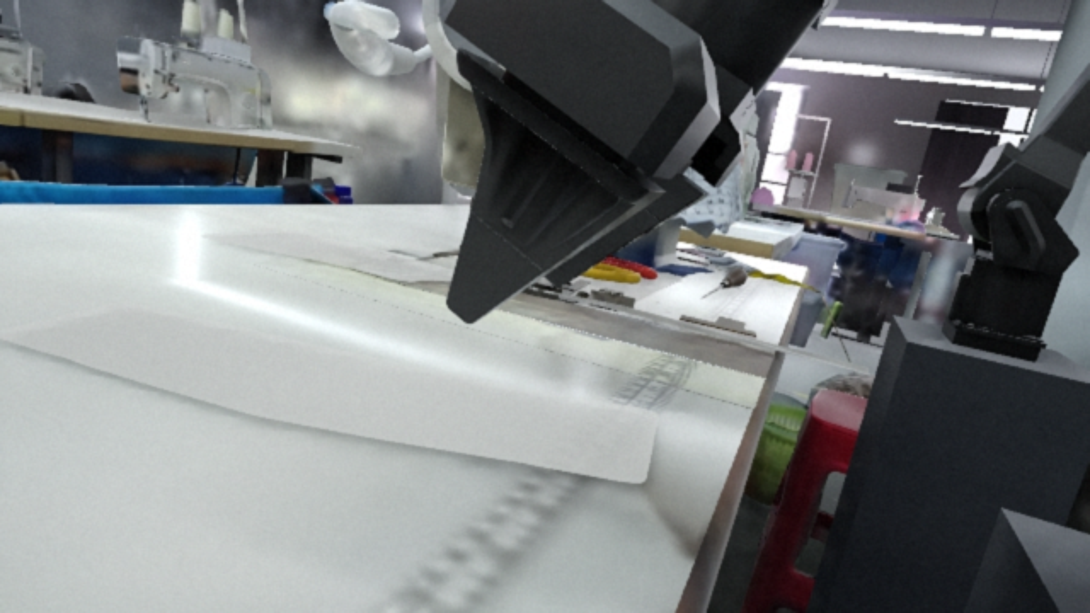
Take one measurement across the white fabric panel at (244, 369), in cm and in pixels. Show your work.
Physical size ≈ 24.0 cm
Edges: (24, 323), (651, 454)
Size in pixels = √((651 − 24)² + (454 − 323)²) = 641 px
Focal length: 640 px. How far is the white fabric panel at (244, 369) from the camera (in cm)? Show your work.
Depth = focal length × physical size ÷ size in pixels = 640 × 24.0 ÷ 641 = 24.0 cm
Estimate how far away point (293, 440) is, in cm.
19.5
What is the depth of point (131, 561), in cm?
13.4
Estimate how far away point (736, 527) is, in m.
1.692
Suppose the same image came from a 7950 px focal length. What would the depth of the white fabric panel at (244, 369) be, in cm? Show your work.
Depth = focal length × physical size ÷ size in pixels = 7950 × 24.0 ÷ 641 = 297.7 cm
